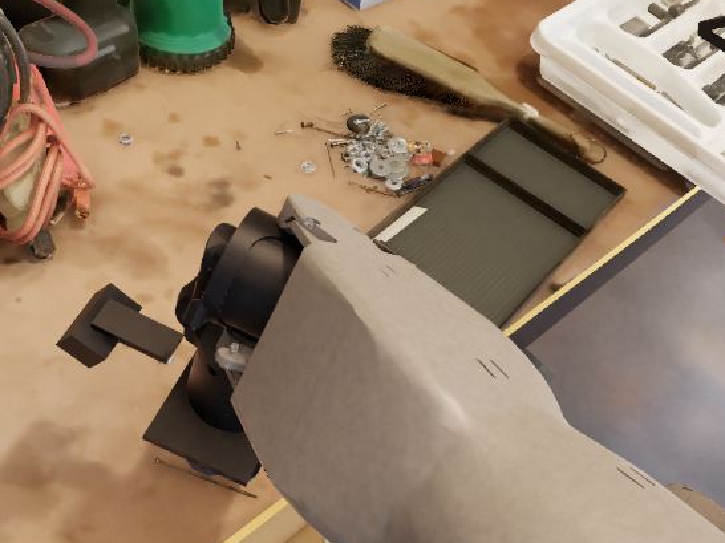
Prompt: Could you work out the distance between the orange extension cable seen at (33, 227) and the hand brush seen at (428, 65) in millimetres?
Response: Around 424 mm.

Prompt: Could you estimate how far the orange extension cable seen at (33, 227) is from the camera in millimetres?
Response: 729 mm or so.

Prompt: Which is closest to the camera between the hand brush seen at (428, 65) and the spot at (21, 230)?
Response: Looks like the spot at (21, 230).

